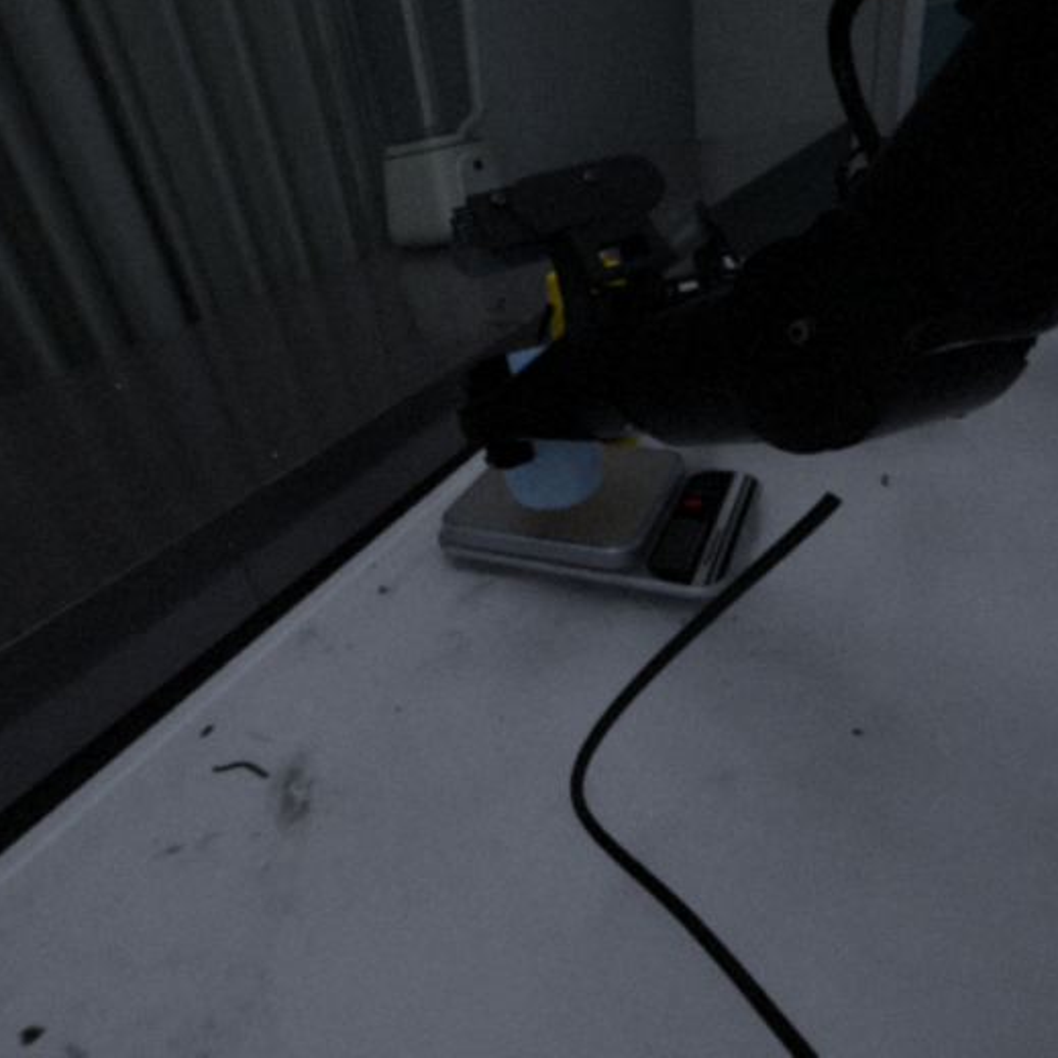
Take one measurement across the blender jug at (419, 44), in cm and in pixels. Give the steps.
Physical size ~ 20.4 cm
Edge pixels: (364, 58), (478, 31)
Size in the image = sqrt((478 - 364)**2 + (58 - 31)**2) = 117 px
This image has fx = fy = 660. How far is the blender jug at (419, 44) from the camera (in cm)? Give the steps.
Depth = focal length * physical size / size in the image = 660 * 20.4 / 117 = 115.1 cm
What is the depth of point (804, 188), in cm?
173.2
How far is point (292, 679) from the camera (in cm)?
40.8
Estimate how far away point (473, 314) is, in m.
0.742
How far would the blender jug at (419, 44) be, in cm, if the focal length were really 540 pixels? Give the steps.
Depth = focal length * physical size / size in the image = 540 * 20.4 / 117 = 94.2 cm
